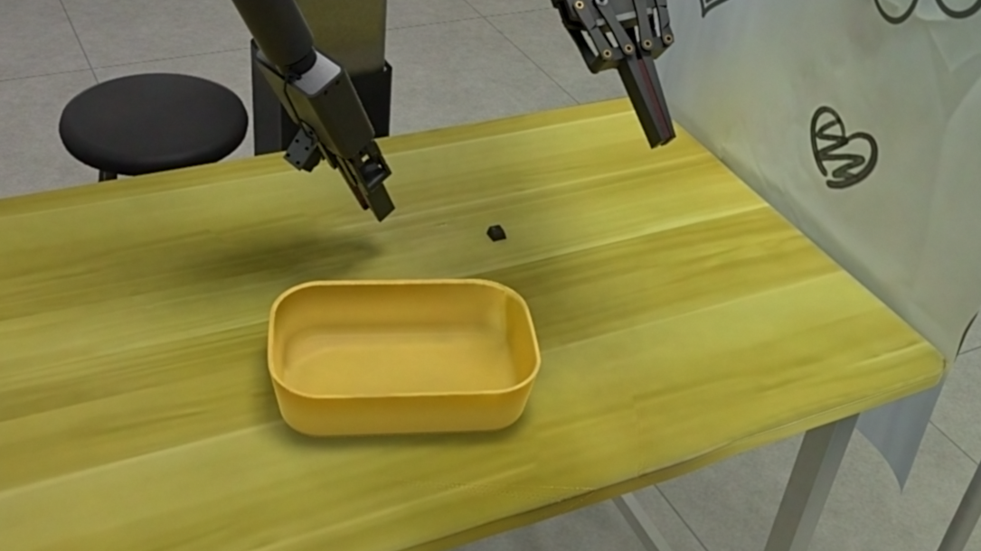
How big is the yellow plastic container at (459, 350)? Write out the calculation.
Actual size ≈ 24.7 cm
Edge pixels: (267, 360), (539, 353)
Apparent size = sqrt((539 - 267)^2 + (360 - 353)^2) = 272 px
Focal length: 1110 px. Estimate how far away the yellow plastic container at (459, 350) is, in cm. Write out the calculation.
Distance from the camera = focal length * actual size / apparent size = 1110 * 24.7 / 272 = 100.8 cm
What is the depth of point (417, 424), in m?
0.978
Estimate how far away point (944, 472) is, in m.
2.046
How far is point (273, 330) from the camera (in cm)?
100.6
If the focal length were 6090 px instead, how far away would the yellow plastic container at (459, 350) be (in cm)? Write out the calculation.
Distance from the camera = focal length * actual size / apparent size = 6090 * 24.7 / 272 = 553.0 cm
